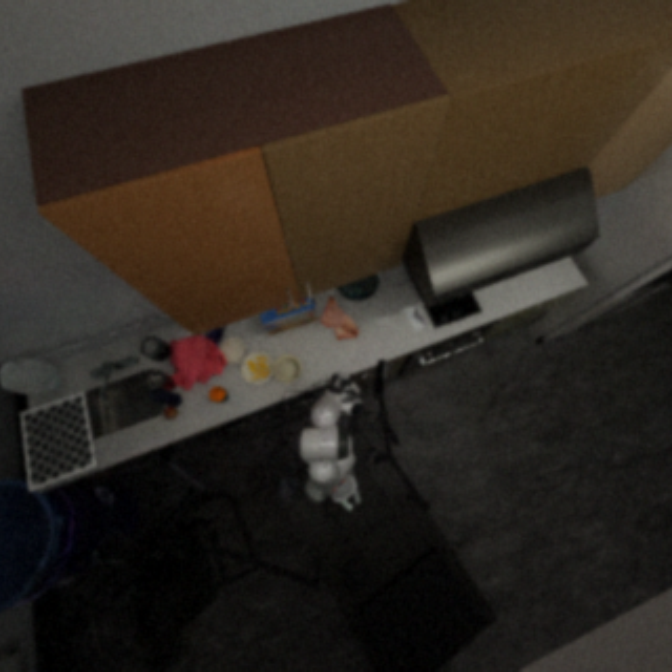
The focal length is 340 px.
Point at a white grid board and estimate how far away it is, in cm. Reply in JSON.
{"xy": [59, 431], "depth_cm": 173.8}
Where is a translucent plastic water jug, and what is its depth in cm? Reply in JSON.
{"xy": [49, 379], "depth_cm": 175.7}
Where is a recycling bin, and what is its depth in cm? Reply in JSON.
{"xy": [26, 523], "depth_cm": 203.4}
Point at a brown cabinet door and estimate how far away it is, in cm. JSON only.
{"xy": [330, 223], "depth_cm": 106.9}
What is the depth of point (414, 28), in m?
0.887
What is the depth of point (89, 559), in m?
1.816
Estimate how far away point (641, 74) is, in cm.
97.9
